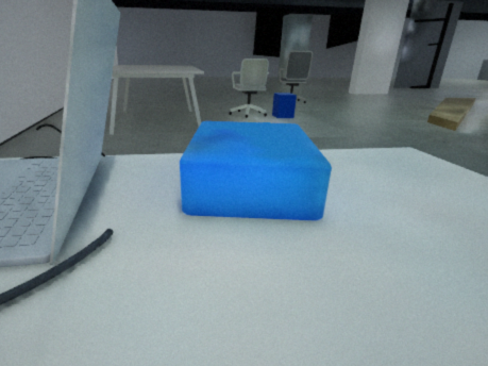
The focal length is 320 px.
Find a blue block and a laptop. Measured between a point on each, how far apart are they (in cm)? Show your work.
Blue block: pixel (231, 183), depth ≈ 42.4 cm
Laptop: pixel (45, 202), depth ≈ 45.5 cm
Gap in the image plane ≈ 26.1 cm
Depth gap = 45.5 − 42.4 = 3.1 cm
Distance = √(gap in the image plane² + depth gap²) = √(26.1² + 3.1²) = 26.3 cm
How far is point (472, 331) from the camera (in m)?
0.268
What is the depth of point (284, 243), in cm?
38.8
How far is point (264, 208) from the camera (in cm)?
43.5
